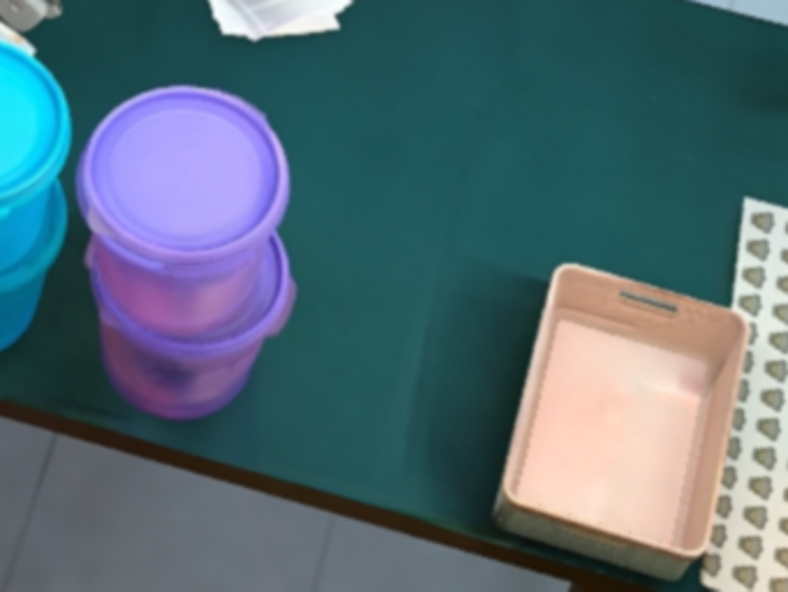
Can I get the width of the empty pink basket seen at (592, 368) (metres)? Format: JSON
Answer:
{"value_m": 0.22}
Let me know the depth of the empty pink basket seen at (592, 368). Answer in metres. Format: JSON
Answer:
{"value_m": 3.17}
